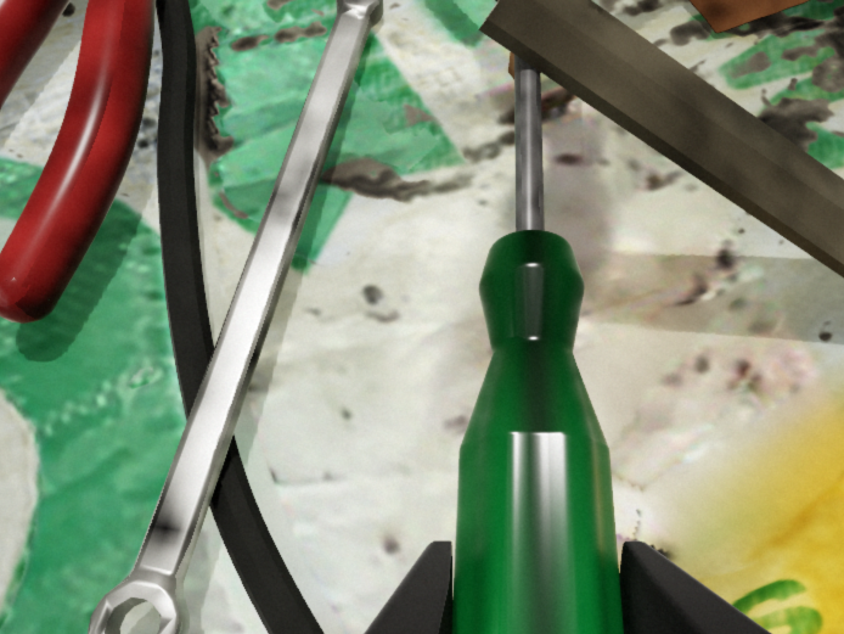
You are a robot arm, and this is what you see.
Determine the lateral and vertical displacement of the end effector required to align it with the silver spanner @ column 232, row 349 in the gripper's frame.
left 6.4 cm, then up 0.5 cm
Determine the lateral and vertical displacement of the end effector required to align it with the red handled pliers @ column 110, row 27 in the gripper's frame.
left 10.3 cm, then up 7.4 cm
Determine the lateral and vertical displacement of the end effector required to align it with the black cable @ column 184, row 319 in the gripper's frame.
left 7.9 cm, then up 0.9 cm
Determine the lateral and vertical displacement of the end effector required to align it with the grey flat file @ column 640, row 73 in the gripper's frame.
right 2.4 cm, then up 6.5 cm
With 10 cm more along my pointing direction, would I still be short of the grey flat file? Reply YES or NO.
NO
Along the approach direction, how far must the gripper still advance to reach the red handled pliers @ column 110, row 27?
12.4 cm
